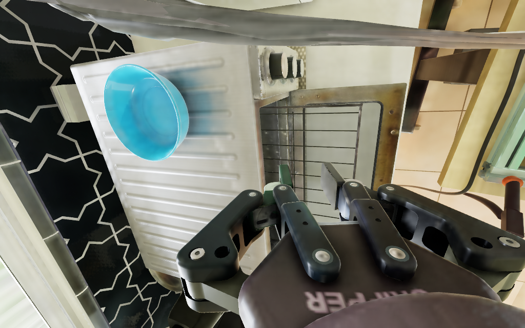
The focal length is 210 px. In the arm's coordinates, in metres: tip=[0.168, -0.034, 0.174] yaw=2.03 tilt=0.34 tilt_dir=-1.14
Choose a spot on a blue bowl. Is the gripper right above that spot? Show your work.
Blue bowl: at (145, 124)
Going straight down, the gripper lands at: (326, 117)
Offset right in the image: about -0.237 m
Offset up in the image: about 0.021 m (as if seen from straight overhead; perspective puts the point's pixel below the landing spot)
Image right, in the arm's axes = (cos(yaw), sin(yaw)) = (cos(2.03), sin(2.03)) = (-0.443, 0.896)
Image up, in the arm's axes = (-sin(yaw), cos(yaw)) = (-0.896, -0.443)
Move = offset right * image right + offset up * image up = -0.237 * (-0.443, 0.896) + 0.021 * (-0.896, -0.443) = (0.086, -0.222) m
New position = tip + move = (0.168, -0.034) + (0.086, -0.222) = (0.254, -0.256) m
Distance to move = sqrt(0.086^2 + (-0.222)^2) = 0.238 m
Lined up (within 0.02 m)? 0.238 >= 0.02, so no
